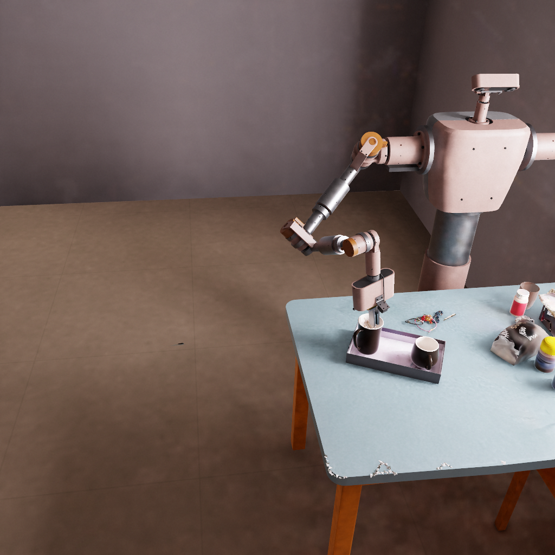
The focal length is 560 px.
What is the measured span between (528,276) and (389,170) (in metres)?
1.264

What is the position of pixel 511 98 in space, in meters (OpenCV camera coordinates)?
(1.189, -0.911, 2.841)

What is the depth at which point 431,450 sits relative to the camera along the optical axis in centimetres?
149.0

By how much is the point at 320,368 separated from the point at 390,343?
10.55 inches

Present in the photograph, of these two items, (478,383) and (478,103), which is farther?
(478,103)

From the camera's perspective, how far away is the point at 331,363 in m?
1.763

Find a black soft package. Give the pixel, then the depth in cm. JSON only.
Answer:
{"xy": [519, 339], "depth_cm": 176.6}

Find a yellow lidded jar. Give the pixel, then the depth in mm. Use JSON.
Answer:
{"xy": [548, 366], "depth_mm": 1734}

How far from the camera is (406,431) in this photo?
154.2 cm

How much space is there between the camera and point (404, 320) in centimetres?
196.1

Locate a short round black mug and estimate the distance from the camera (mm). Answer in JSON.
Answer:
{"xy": [427, 354], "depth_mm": 1707}

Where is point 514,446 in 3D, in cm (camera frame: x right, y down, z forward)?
(64.0, 45.6, 150.9)

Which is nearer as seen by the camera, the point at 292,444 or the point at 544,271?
the point at 292,444

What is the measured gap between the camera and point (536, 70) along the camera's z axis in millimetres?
2611

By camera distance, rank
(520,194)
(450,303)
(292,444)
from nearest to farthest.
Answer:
(450,303), (292,444), (520,194)

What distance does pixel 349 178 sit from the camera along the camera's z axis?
6.316ft

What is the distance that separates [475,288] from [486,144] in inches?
22.45

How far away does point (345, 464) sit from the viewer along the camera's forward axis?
4.741 feet

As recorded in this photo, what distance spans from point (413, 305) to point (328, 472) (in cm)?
79.8

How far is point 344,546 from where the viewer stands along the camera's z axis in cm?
166.1
